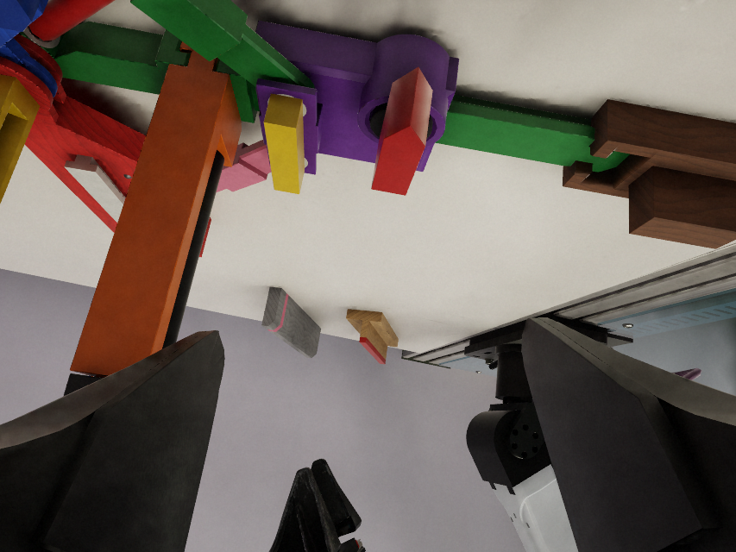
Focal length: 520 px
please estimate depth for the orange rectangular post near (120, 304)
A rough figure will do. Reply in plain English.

About 17 cm from the camera.

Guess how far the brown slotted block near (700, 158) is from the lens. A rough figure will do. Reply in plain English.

Roughly 21 cm from the viewpoint.

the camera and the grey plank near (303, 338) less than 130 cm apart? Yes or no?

Yes.

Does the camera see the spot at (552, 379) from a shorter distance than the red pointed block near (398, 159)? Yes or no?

Yes.

